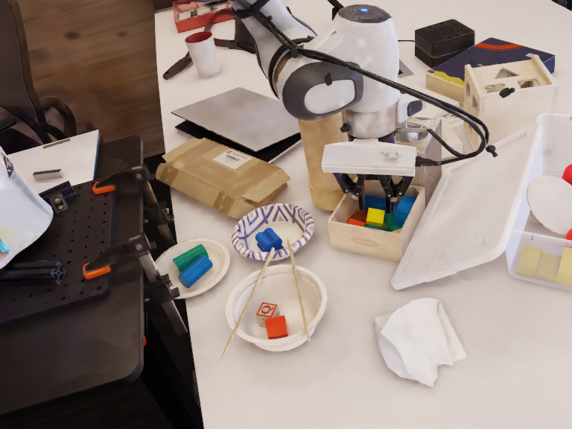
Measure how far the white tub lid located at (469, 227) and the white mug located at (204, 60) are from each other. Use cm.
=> ~104.8 cm
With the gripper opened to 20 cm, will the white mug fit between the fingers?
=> Yep
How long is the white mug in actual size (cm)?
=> ~13.2 cm
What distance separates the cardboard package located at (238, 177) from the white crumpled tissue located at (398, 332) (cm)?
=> ~49.2 cm
